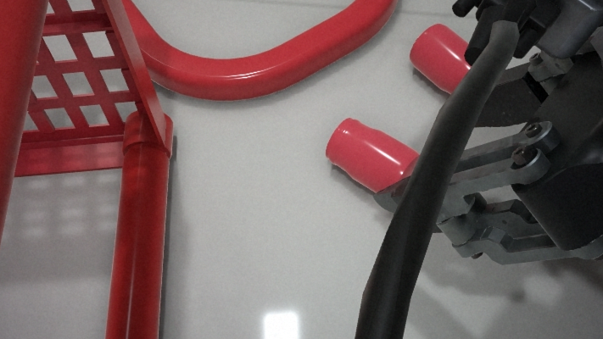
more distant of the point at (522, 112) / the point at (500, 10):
The point at (522, 112).
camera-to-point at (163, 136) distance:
36.0 centimeters.
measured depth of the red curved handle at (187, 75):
38.4 centimeters.
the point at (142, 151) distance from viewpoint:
35.5 centimeters.
